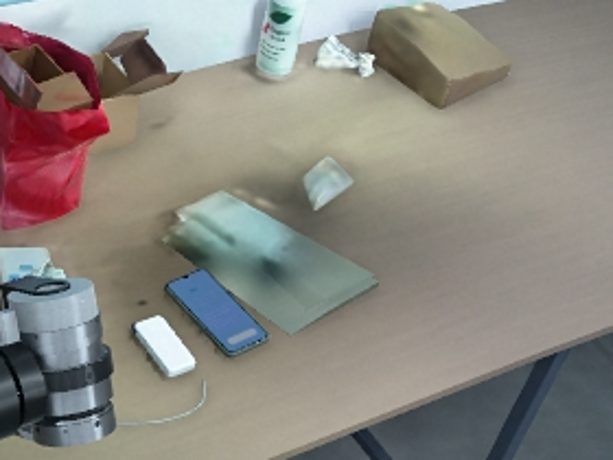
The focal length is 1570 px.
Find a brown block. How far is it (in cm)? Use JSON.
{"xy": [397, 42], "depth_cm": 269.4}
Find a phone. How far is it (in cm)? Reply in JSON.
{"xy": [206, 299], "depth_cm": 228.6}
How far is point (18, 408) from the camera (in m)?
1.466
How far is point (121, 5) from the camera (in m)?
2.477
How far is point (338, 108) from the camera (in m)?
2.650
